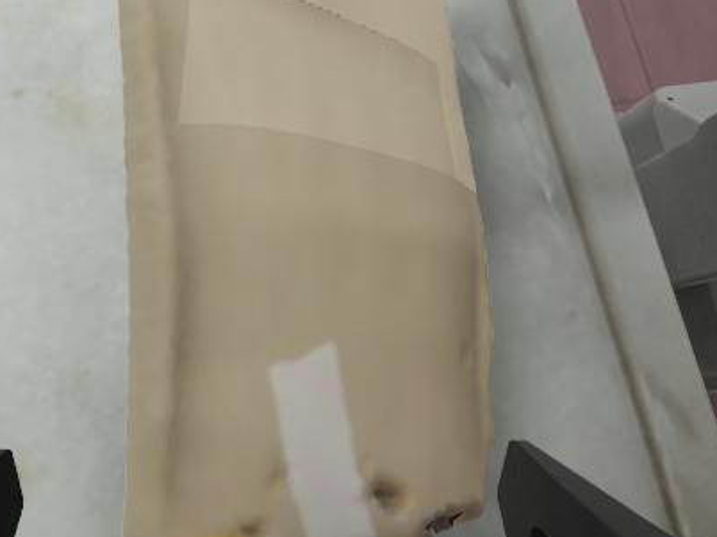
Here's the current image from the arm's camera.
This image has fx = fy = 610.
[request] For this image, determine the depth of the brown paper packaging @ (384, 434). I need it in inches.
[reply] ~6.6 in
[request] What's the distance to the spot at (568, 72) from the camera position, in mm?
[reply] ~292 mm
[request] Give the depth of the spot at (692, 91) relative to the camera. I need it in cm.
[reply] ~104.2 cm
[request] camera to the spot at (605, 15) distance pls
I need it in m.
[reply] ~1.520 m
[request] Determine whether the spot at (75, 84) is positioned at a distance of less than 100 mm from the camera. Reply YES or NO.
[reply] NO
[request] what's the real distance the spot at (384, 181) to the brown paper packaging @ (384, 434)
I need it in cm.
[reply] ~7.0 cm
